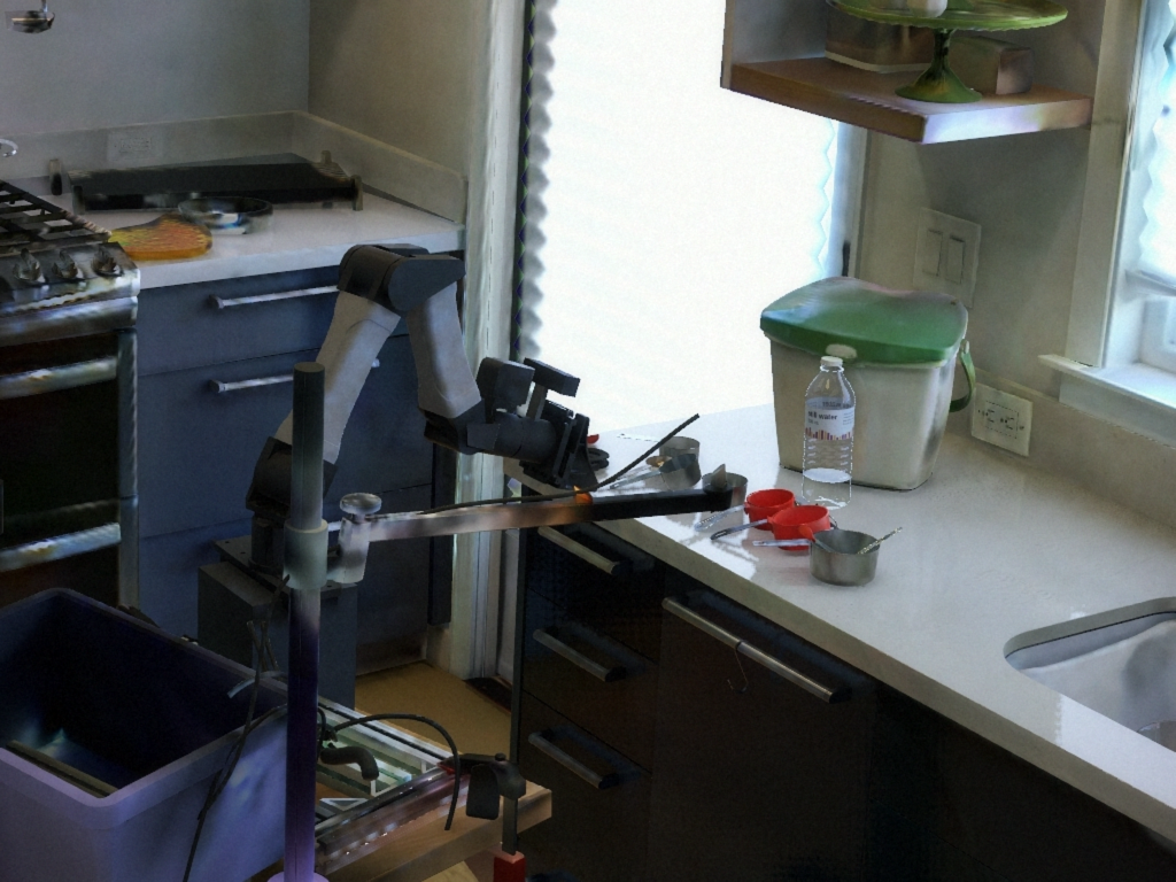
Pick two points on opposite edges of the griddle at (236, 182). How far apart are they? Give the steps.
Actual span ~ 55.1 cm
Endpoints: (67, 185), (361, 180)
Span in pixels = sqrt((361 - 67)**2 + (185 - 180)**2) = 294 px
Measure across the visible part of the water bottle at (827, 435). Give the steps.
Actual span ~ 6.4 cm
Endpoints: (804, 435), (853, 437)
Span in pixels = sqrt((853 - 804)**2 + (437 - 435)**2) = 49 px
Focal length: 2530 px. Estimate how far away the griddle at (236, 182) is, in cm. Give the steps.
Depth = focal length * actual span / span in pixels = 2530 * 55.1 / 294 = 474.2 cm
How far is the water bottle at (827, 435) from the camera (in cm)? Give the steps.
Depth = focal length * actual span / span in pixels = 2530 * 6.4 / 49 = 330.4 cm
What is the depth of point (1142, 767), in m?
2.643
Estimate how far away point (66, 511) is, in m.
4.314
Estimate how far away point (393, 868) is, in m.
2.697
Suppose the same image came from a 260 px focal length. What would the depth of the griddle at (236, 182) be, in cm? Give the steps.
Depth = focal length * actual span / span in pixels = 260 * 55.1 / 294 = 48.7 cm
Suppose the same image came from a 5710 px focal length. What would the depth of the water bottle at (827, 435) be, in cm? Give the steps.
Depth = focal length * actual span / span in pixels = 5710 * 6.4 / 49 = 745.8 cm
